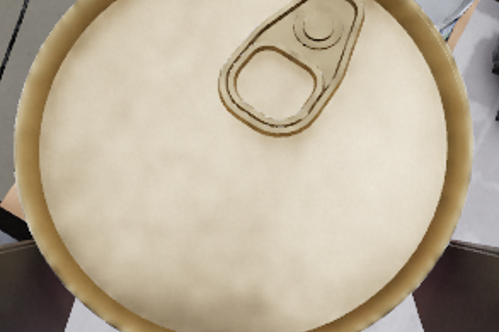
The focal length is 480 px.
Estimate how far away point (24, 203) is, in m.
0.09
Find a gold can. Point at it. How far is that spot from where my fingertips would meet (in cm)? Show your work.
Where the fingertips would meet: at (239, 252), depth ~ 10.6 cm
Gold can: at (418, 26), depth ~ 9.5 cm
Forward = object depth - fingertip depth = 9.5 - 10.6 = -1.1 cm
Right of the fingertips ~ 3.5 cm
Down from the fingertips ~ -4.5 cm
Distance = sqrt(forward**2 + right**2 + down**2) = sqrt((-1.1)**2 + 3.5**2 + (-4.5)**2) = 5.8 cm
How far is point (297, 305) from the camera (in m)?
0.09
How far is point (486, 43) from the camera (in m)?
0.47
